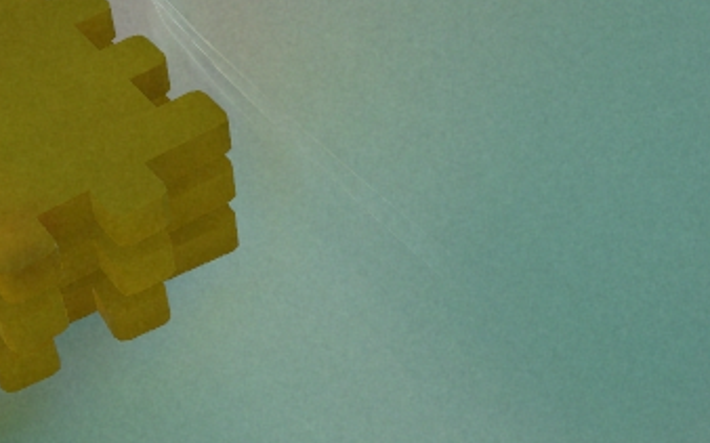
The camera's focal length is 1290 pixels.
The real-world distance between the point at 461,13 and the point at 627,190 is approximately 2.0 centimetres.
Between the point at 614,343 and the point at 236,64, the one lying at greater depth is the point at 236,64.
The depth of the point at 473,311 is 12.5 centimetres.
